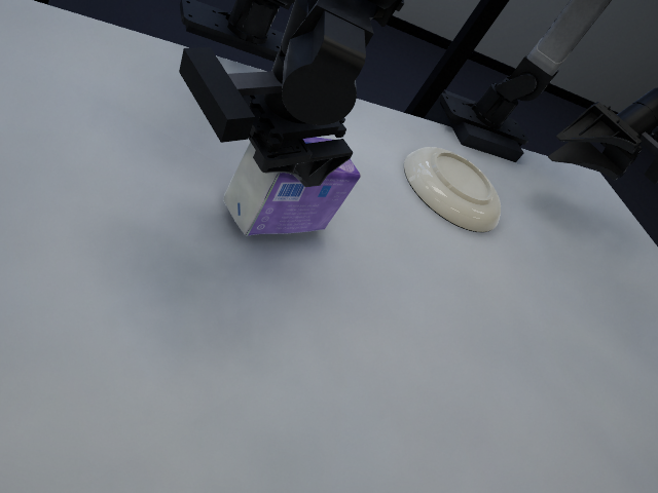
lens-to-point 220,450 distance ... 20.2 inches
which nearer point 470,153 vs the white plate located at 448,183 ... the white plate located at 448,183
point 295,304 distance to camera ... 26.3 inches
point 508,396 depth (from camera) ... 28.7 inches
